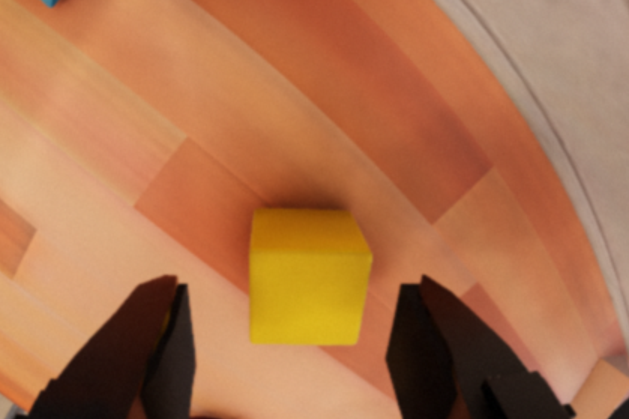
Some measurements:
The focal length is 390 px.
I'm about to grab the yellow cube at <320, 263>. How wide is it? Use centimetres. 2.9 centimetres
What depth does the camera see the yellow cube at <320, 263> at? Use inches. 3.6 inches
